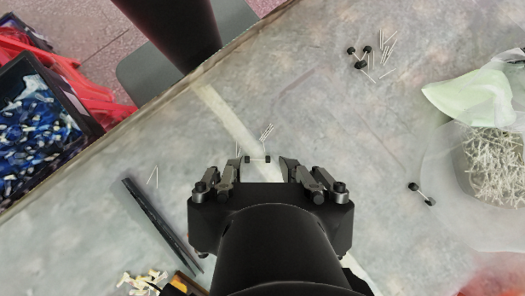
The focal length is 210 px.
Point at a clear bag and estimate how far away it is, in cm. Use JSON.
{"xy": [482, 176], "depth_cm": 16.7}
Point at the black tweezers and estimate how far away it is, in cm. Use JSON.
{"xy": [167, 235], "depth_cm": 23.5}
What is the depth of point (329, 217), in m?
0.102
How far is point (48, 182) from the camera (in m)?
0.249
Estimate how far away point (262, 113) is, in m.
0.252
